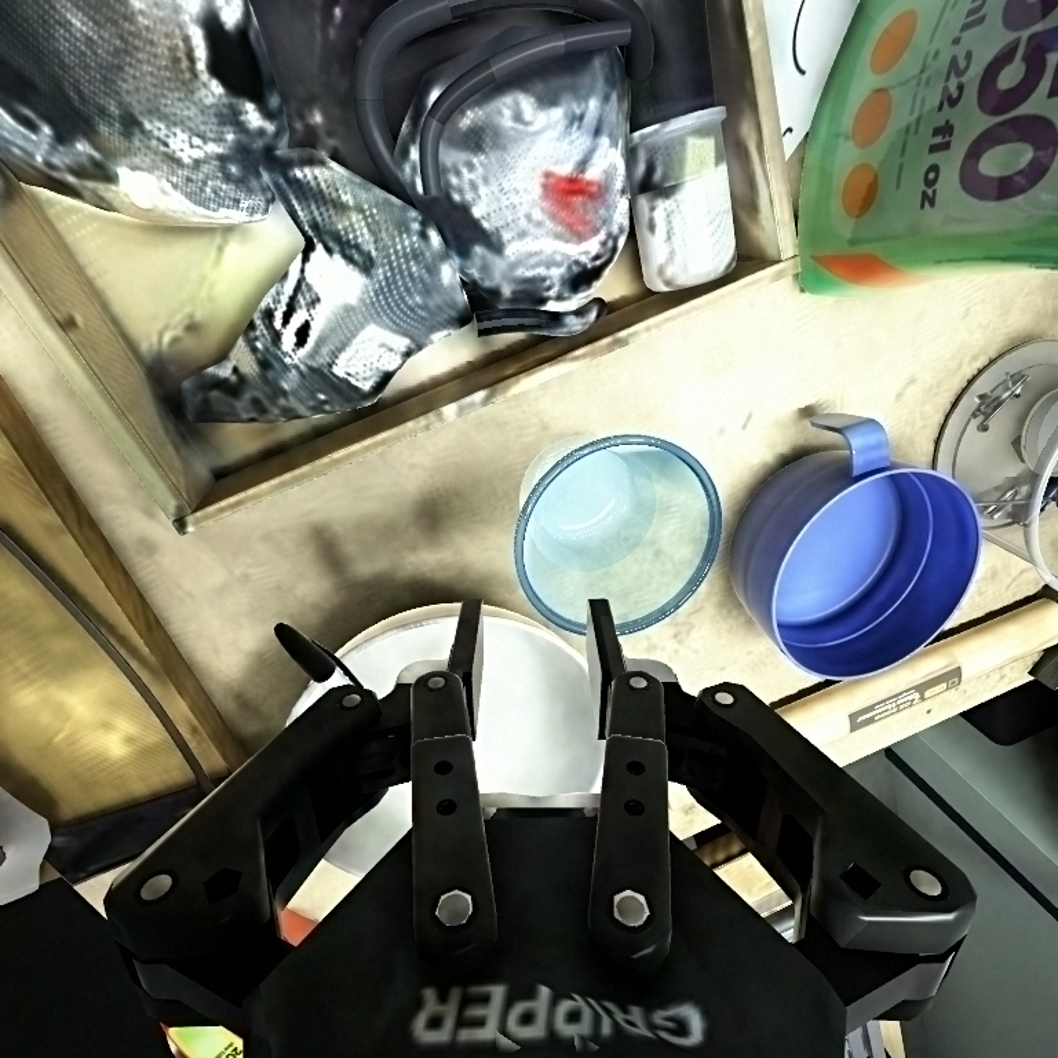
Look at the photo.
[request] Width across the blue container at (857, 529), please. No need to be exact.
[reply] ~0.11 m.
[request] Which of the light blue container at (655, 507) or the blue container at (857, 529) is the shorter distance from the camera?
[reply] The light blue container.
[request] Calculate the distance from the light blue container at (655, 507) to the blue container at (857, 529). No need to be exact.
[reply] ~0.13 m.
